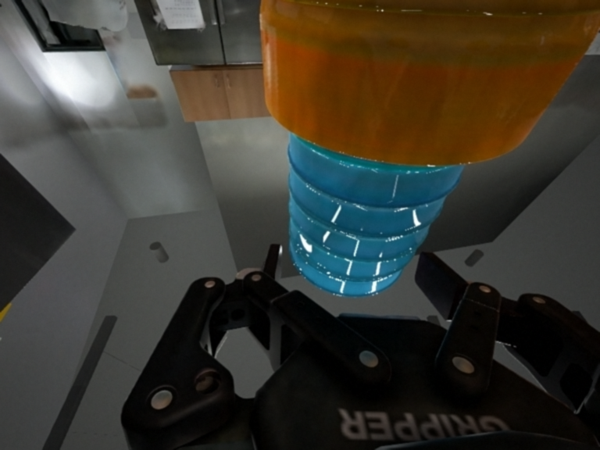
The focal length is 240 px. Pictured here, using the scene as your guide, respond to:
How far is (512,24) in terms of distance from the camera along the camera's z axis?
0.041 meters

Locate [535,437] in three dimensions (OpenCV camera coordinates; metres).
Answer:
(0.031, 0.028, 0.032)

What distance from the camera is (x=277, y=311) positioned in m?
0.085

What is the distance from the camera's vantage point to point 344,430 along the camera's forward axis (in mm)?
54

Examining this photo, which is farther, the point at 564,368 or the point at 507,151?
the point at 564,368

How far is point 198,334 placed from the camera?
0.245 ft

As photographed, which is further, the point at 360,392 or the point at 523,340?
the point at 523,340

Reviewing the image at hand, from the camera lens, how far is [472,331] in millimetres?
76

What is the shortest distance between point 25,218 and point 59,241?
0.128 m

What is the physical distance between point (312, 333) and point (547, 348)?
10.2 cm

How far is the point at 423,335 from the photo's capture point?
8.2 centimetres

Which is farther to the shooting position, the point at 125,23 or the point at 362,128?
the point at 125,23

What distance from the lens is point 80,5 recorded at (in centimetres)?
30.7

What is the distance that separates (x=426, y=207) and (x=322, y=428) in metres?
0.074

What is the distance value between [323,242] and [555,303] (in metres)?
0.097

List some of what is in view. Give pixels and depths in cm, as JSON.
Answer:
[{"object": "orange plastic tumbler", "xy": [494, 82], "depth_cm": 4.7}, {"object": "blue cup", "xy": [315, 256], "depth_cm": 12.0}]

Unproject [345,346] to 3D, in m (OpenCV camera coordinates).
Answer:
(0.013, 0.034, 0.068)

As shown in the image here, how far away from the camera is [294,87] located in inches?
2.38
